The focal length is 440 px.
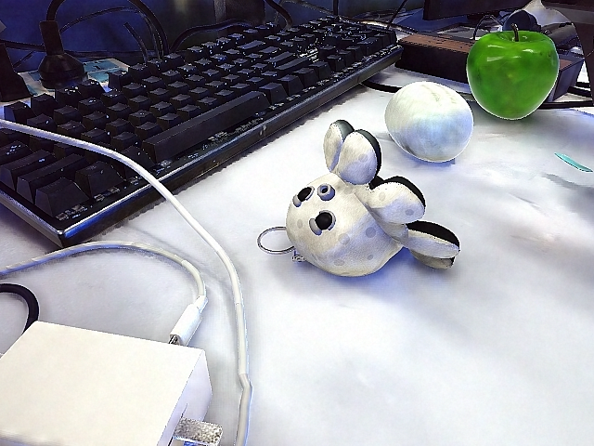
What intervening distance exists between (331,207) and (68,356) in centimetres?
12.2

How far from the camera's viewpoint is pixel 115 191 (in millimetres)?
267

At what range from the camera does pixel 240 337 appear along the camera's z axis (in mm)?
189

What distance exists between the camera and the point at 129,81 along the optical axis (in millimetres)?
366

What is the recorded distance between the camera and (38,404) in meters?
0.137

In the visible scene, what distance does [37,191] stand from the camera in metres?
0.241

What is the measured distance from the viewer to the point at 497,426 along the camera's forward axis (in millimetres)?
163

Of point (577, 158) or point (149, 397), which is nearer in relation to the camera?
point (149, 397)

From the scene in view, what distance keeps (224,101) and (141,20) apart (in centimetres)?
26.2

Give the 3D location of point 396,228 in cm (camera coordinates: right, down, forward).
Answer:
(4.6, 0.2, 20.0)

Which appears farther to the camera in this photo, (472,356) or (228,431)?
(472,356)

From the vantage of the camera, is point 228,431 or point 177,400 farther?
point 228,431

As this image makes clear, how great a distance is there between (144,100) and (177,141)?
63mm

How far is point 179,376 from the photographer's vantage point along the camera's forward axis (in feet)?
0.478

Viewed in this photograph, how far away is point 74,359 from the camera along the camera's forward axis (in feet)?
0.497

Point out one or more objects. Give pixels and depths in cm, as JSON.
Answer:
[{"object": "green apple", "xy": [527, 65], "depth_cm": 37.0}, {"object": "black keyboard", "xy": [166, 122], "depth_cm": 30.8}, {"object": "white ovoid", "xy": [438, 125], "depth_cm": 31.2}, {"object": "white charging cable", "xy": [239, 318], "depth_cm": 19.7}, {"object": "black cables", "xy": [30, 321], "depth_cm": 20.0}]

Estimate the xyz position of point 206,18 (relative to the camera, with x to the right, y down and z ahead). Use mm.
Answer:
(-120, -271, 581)

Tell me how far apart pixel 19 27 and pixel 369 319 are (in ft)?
1.502
